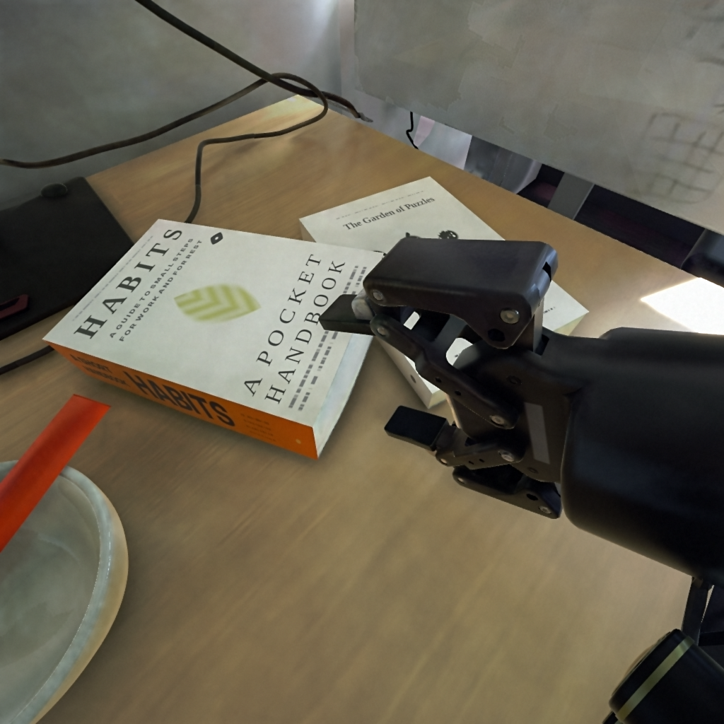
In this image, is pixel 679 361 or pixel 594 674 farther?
pixel 594 674

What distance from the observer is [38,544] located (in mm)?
214

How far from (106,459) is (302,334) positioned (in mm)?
174

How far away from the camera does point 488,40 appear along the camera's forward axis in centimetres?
47.5

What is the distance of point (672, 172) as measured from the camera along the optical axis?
0.433 meters

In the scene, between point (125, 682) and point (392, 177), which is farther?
point (392, 177)

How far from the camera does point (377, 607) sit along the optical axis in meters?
0.210

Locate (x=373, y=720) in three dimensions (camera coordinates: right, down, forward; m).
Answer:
(0.006, 0.189, 0.184)

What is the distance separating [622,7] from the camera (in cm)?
37.8

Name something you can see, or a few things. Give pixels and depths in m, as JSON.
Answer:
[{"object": "white book", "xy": [220, 290], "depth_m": 0.261}, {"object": "black cable", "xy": [156, 11], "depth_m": 0.306}]

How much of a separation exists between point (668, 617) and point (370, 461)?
0.657 ft

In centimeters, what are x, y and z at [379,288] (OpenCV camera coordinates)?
(0.6, -2.6, 12.5)

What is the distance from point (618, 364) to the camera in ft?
0.341

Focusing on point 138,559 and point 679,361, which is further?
point 138,559

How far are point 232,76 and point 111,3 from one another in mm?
168

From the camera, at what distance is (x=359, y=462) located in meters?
0.258

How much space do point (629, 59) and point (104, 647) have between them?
0.707 metres

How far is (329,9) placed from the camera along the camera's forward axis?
23.46 inches
